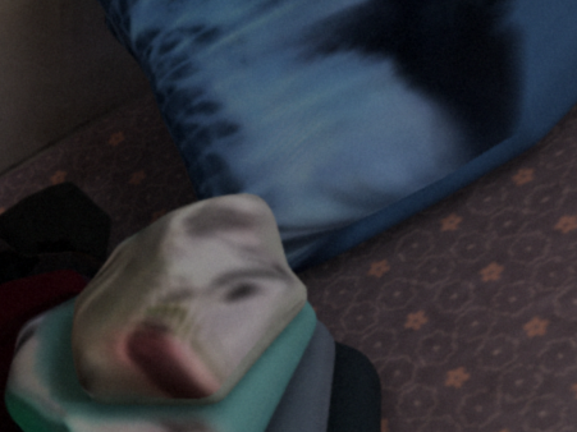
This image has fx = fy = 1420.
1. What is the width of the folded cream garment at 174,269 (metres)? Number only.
0.23
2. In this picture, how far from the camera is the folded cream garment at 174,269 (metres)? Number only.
1.40
